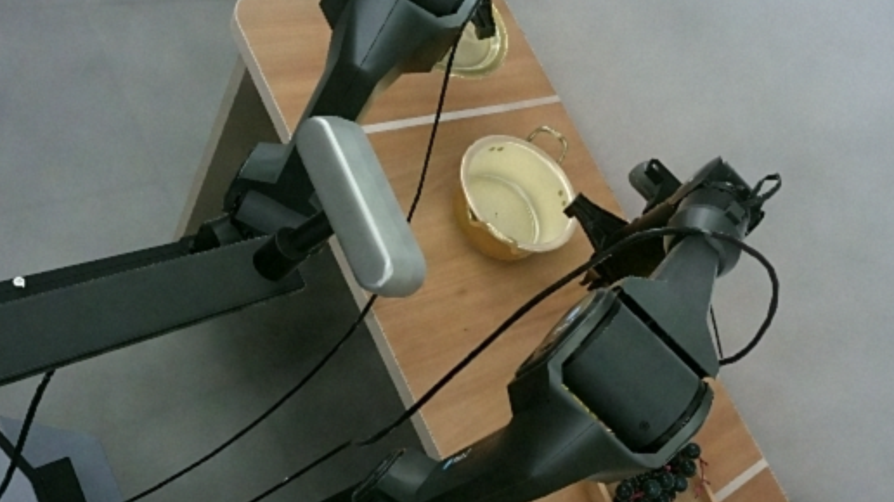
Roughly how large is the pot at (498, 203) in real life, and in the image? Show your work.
True span: about 16.0 cm
Edges: (504, 135), (521, 257)
Apparent span = sqrt((521 - 504)^2 + (257 - 135)^2) = 123 px
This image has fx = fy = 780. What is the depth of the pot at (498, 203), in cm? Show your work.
Distance = focal length * true span / apparent span = 780 * 16.0 / 123 = 101.5 cm
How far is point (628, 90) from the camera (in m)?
1.09
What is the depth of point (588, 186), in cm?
114.1
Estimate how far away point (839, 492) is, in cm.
100.3
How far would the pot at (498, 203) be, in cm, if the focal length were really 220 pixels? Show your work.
Distance = focal length * true span / apparent span = 220 * 16.0 / 123 = 28.6 cm
